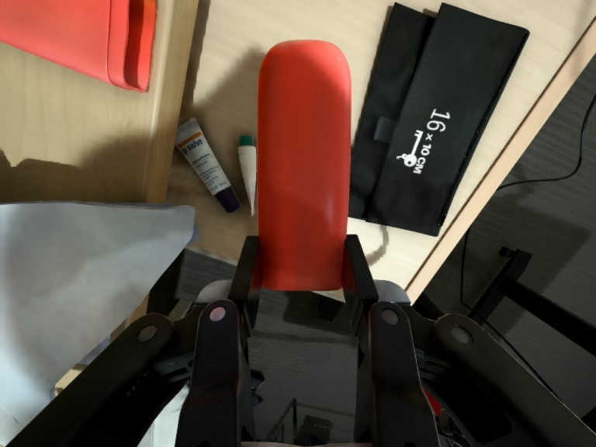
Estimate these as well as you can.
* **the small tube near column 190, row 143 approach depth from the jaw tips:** 0.10m
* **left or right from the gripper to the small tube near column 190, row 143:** left
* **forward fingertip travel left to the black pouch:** 0.11m
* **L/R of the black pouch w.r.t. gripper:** right
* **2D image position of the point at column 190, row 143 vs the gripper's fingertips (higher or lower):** higher
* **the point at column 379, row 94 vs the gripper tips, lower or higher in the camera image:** higher
